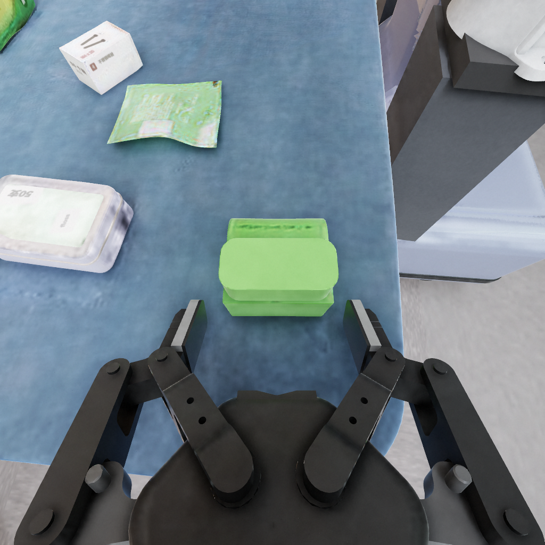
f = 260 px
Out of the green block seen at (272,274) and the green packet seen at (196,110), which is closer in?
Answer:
the green block
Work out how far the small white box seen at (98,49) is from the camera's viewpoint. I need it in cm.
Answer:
approximately 24.3 centimetres
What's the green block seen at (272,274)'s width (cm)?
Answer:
approximately 6.1 centimetres
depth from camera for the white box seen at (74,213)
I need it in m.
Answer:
approximately 0.177 metres
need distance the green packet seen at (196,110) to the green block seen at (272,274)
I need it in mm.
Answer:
approximately 211 millimetres
